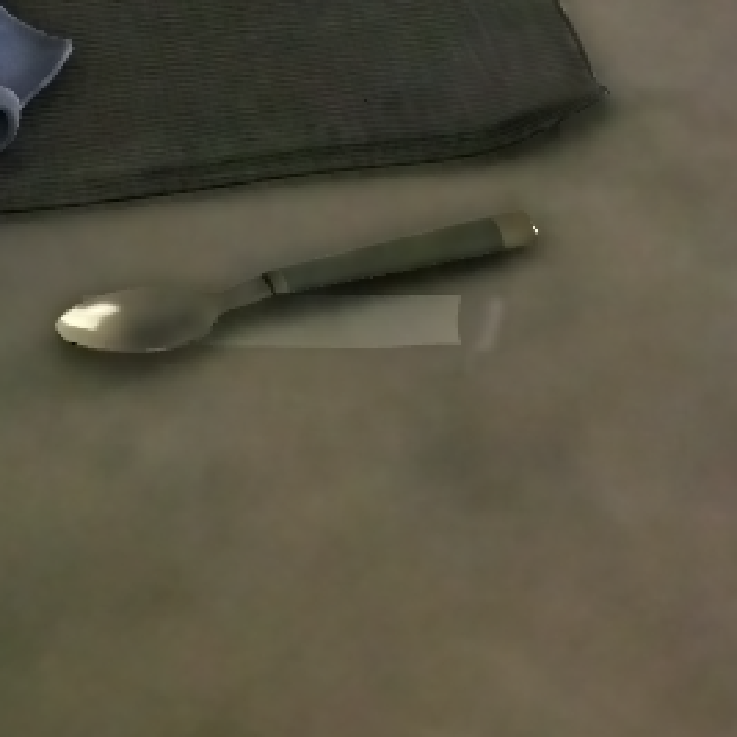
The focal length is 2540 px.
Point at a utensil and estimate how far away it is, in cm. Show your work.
Pixel: (81, 327)
Endpoints: (60, 337), (534, 241)
Span in pixels = sqrt((534 - 60)**2 + (337 - 241)**2) = 484 px
True span ~ 15.9 cm
Depth = focal length * true span / span in pixels = 2540 * 15.9 / 484 = 83.4 cm
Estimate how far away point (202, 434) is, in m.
0.76
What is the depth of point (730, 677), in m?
0.70
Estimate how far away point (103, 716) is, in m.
0.68
